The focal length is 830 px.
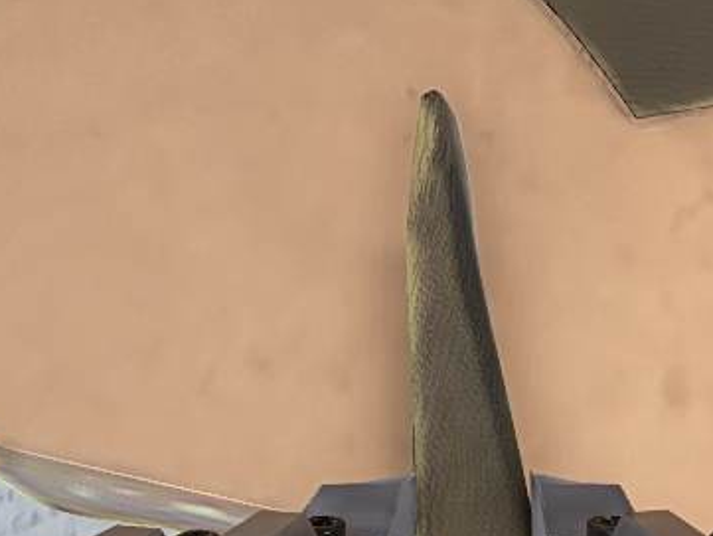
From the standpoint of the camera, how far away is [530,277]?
0.644 feet

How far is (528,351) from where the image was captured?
0.192 m

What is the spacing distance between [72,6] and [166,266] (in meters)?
0.079

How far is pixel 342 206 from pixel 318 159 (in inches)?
0.56

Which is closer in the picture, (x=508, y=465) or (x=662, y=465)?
(x=508, y=465)

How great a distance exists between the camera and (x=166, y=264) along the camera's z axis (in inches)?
8.26

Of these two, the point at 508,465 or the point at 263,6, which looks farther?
the point at 263,6

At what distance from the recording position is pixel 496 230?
0.200 metres

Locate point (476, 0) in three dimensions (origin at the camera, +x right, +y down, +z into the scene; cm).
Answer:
(3.2, -7.1, 21.6)

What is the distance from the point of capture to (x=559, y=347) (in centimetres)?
19.1

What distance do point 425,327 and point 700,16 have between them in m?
0.119

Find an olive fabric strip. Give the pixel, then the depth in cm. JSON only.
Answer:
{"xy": [473, 446], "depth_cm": 15.0}

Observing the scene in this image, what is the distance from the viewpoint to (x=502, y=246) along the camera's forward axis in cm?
19.9

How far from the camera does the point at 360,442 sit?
0.193m

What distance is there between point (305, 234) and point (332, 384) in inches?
1.46

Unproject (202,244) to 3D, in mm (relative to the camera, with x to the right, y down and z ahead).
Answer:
(-36, -6, 210)

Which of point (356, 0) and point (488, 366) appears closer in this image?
point (488, 366)

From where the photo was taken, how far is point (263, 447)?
0.642 feet
